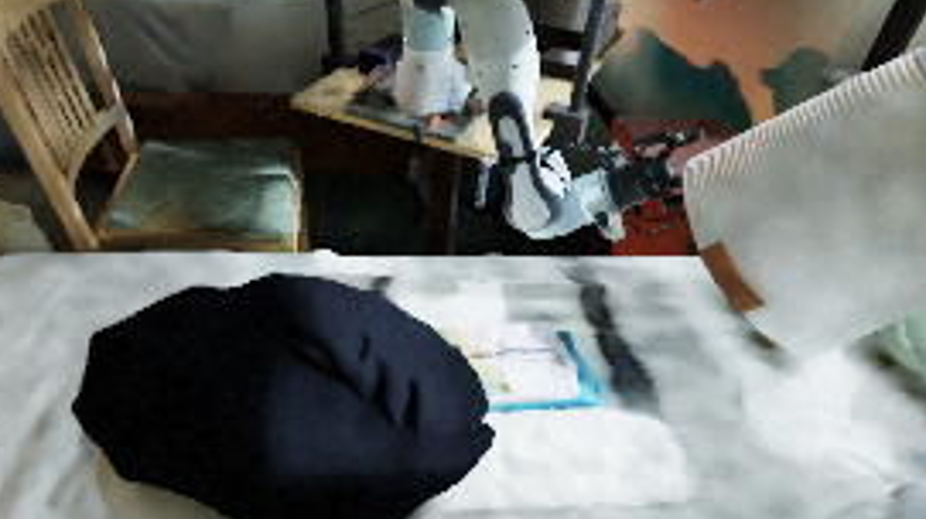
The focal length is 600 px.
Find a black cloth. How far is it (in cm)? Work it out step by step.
Position in the image: (240, 377)
Edges: (110, 324), (461, 481)
Size in pixels = sqrt((461 - 110)^2 + (481 - 324)^2) = 385 px
Physical size: about 50.2 cm
Distance = focal length * physical size / size in pixels = 600 * 50.2 / 385 = 78.2 cm
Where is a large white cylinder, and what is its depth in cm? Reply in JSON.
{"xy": [893, 182], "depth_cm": 78.4}
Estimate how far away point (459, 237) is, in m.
2.43
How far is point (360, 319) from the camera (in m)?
0.90
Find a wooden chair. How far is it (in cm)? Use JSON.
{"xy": [251, 196], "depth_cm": 140.6}
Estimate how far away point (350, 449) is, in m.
0.76
